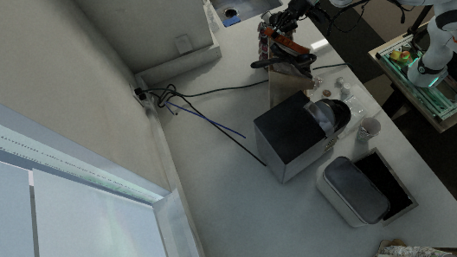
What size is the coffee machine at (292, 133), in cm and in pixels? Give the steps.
Actual size ≈ 40.3 cm
Edges: (262, 156), (340, 100)
Size in pixels = √((340 - 262)² + (156 - 100)²) = 96 px
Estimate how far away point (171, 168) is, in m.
1.143
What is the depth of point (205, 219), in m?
1.117
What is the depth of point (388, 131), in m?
1.284
